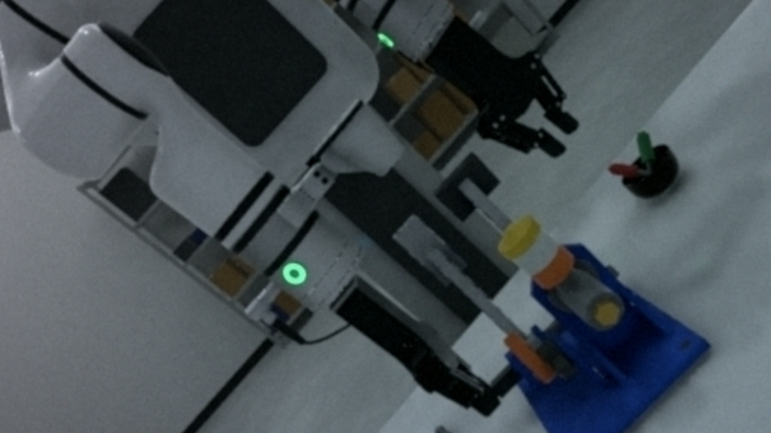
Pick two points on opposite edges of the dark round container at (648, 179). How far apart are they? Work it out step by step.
Actual span ≈ 4.9 cm
Edge pixels: (633, 195), (675, 153)
Span in the image = √((675 − 633)² + (195 − 153)²) = 59 px
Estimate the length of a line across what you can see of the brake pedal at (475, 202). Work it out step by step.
Actual span ≈ 4.1 cm
Edge pixels: (459, 219), (498, 180)
Span in the image = √((498 − 459)² + (219 − 180)²) = 55 px
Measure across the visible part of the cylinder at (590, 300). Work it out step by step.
Actual span ≈ 4.3 cm
Edge pixels: (565, 278), (616, 324)
Span in the image = √((616 − 565)² + (324 − 278)²) = 69 px
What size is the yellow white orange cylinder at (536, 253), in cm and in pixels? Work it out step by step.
Actual span ≈ 4.6 cm
Edge pixels: (508, 227), (563, 279)
Span in the image = √((563 − 508)² + (279 − 227)²) = 76 px
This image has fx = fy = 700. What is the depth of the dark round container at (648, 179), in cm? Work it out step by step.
Depth = focal length × actual span / span in the image = 700 × 4.9 / 59 = 58.1 cm
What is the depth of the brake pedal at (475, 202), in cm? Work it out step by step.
Depth = focal length × actual span / span in the image = 700 × 4.1 / 55 = 52.2 cm
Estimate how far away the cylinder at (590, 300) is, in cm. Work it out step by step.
Depth = focal length × actual span / span in the image = 700 × 4.3 / 69 = 43.6 cm
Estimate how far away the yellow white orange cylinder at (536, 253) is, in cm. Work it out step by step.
Depth = focal length × actual span / span in the image = 700 × 4.6 / 76 = 42.4 cm
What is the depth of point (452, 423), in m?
0.628
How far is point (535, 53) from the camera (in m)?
0.621
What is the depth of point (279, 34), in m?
0.687
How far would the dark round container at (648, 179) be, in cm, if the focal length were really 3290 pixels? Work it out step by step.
Depth = focal length × actual span / span in the image = 3290 × 4.9 / 59 = 273.2 cm
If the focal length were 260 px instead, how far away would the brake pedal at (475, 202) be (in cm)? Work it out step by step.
Depth = focal length × actual span / span in the image = 260 × 4.1 / 55 = 19.4 cm
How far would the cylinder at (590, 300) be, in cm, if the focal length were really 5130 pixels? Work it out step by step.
Depth = focal length × actual span / span in the image = 5130 × 4.3 / 69 = 319.7 cm
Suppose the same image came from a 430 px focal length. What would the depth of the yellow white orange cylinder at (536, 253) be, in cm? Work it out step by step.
Depth = focal length × actual span / span in the image = 430 × 4.6 / 76 = 26.0 cm
